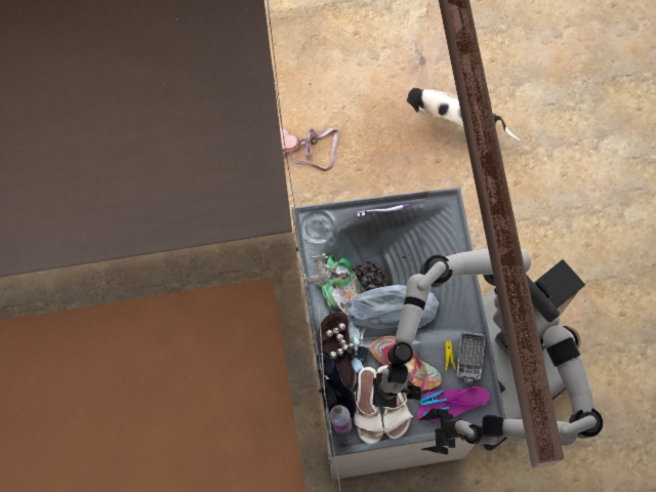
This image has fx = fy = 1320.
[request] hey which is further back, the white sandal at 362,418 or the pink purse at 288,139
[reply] pink purse
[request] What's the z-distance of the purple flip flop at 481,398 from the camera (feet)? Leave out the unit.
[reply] 14.1
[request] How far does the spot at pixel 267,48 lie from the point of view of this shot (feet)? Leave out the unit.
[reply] 12.4
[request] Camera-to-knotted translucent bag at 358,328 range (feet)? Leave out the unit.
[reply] 14.6
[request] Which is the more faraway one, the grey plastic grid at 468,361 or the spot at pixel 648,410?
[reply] spot at pixel 648,410
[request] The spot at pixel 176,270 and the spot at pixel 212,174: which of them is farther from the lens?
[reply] spot at pixel 176,270
